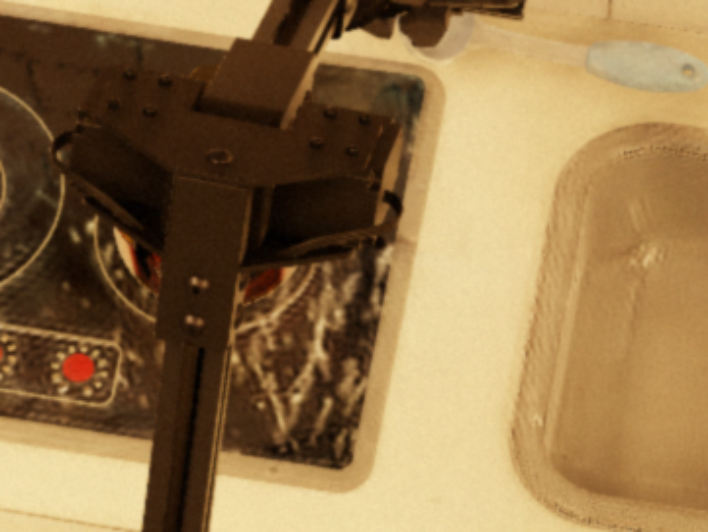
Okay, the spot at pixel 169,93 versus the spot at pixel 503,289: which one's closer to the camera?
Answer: spot at pixel 169,93
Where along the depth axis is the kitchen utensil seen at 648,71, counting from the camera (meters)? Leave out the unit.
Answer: 2.2
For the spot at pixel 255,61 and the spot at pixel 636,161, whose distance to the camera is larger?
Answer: spot at pixel 636,161
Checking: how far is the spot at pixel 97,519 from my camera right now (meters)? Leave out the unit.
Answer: 2.1
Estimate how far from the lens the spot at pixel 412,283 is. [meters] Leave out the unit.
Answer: 2.2
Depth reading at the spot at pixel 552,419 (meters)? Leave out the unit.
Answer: 2.2
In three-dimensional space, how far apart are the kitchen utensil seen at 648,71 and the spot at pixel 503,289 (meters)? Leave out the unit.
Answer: 0.1
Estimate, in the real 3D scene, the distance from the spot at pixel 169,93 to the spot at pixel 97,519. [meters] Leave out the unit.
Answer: 0.4
